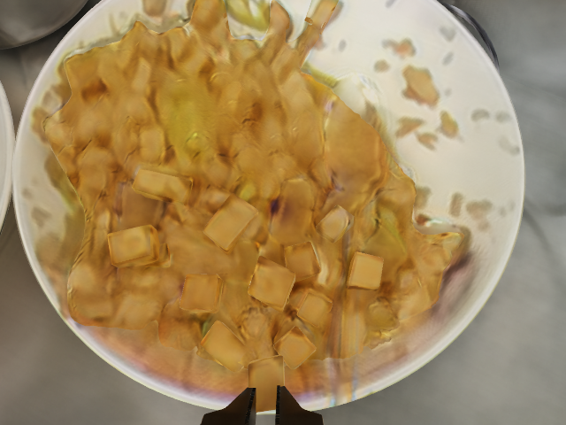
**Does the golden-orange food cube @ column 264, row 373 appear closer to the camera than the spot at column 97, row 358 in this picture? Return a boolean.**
true

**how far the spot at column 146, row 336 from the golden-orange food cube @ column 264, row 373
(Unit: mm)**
76 millimeters

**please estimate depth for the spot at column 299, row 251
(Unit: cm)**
21.5 centimeters

